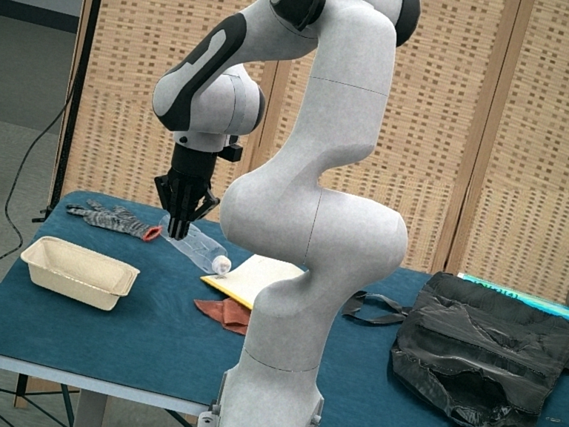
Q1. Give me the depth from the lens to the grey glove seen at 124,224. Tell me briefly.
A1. Estimated at 8.6 feet.

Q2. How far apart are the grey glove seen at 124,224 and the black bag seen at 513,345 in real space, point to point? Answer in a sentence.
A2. My estimate is 2.5 feet.

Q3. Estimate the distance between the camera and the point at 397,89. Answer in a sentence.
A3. It's roughly 10.2 feet from the lens.

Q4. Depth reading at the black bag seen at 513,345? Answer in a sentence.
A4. It's 8.0 feet away.

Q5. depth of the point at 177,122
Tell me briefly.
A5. 7.2 feet or so.

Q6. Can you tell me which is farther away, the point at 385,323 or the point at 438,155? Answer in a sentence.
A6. It would be the point at 438,155.

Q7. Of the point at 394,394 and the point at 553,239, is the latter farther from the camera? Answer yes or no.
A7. yes

